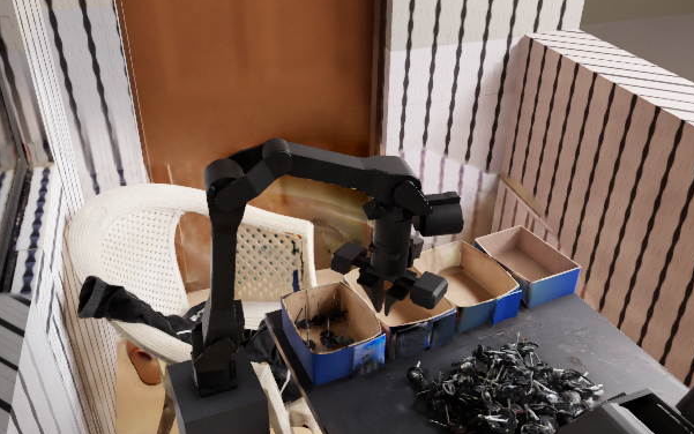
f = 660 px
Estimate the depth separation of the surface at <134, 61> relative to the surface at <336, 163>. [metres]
0.99 meters
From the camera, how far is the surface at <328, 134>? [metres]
2.23 meters
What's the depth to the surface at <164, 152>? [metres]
2.08 meters
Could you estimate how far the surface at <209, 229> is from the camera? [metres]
2.27 meters
